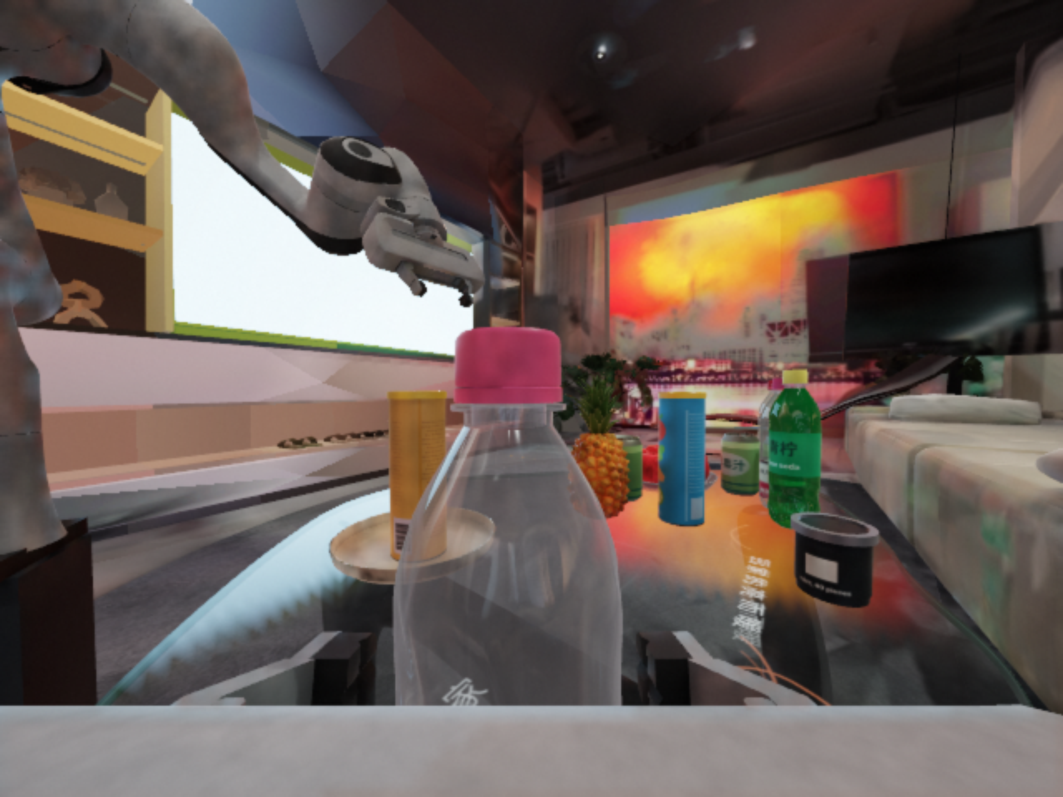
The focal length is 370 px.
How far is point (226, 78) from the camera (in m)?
0.500
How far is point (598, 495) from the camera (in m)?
0.560
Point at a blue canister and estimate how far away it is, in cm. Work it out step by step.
Location: (690, 503)
Edge pixels: (682, 391), (682, 526)
Size in the image = 526 - 391 = 135 px
Actual size ≈ 20.0 cm
Depth = focal length * actual size / size in the image = 370 * 20.0 / 135 = 54.8 cm
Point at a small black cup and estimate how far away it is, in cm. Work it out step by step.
Location: (839, 568)
Edge pixels: (825, 602), (836, 514)
Size in the image = sqrt((836 - 825)^2 + (602 - 514)^2) = 89 px
Actual size ≈ 9.1 cm
Depth = focal length * actual size / size in the image = 370 * 9.1 / 89 = 37.8 cm
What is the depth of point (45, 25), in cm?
43.8
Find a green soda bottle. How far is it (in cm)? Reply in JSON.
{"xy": [796, 407], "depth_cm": 52.7}
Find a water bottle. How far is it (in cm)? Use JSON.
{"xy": [482, 636], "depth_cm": 7.7}
